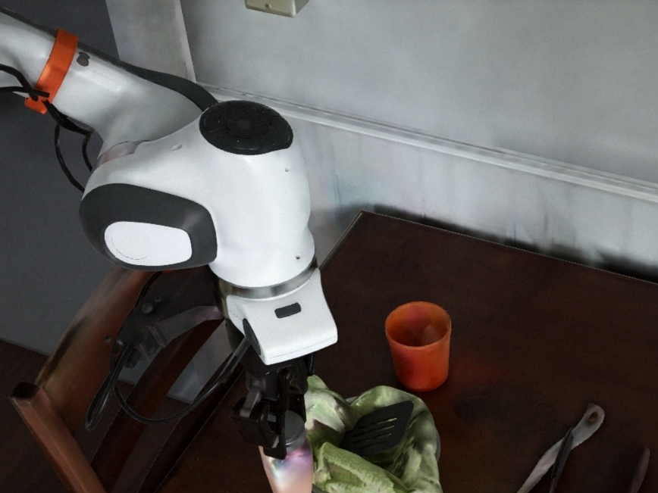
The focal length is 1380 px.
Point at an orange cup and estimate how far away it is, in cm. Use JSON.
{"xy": [418, 335], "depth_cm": 165.7}
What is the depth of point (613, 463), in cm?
153.4
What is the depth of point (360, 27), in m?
1.726
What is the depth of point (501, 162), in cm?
174.8
